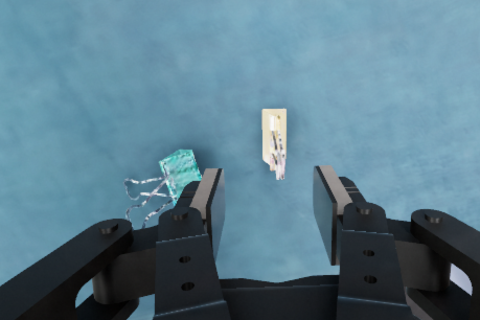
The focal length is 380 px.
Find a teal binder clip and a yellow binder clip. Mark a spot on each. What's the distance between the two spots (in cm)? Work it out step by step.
Teal binder clip: at (178, 173), depth ≈ 22.3 cm
Yellow binder clip: at (274, 139), depth ≈ 20.4 cm
Difference in the image plane ≈ 6.1 cm
Depth difference = 22.3 − 20.4 = 1.9 cm
Total distance = √(difference in the image plane² + depth difference²) = √(6.1² + 1.9²) = 6.4 cm
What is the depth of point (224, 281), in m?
0.08
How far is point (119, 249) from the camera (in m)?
0.10
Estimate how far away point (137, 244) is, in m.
0.10
